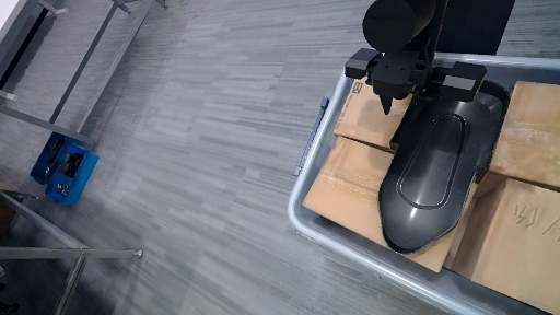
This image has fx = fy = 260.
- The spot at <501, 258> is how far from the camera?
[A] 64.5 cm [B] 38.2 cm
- [B] 38.2 cm
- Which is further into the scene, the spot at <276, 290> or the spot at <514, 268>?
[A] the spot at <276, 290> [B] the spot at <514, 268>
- [A] the spot at <276, 290>
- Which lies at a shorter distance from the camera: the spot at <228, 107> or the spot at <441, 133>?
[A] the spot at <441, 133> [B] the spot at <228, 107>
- [A] the spot at <441, 133>
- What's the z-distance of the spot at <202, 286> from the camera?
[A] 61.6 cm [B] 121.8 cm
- [B] 121.8 cm
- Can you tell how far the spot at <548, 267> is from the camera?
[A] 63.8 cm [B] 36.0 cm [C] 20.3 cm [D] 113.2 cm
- [B] 36.0 cm
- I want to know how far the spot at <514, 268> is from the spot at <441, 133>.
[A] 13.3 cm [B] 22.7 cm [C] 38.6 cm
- [B] 22.7 cm
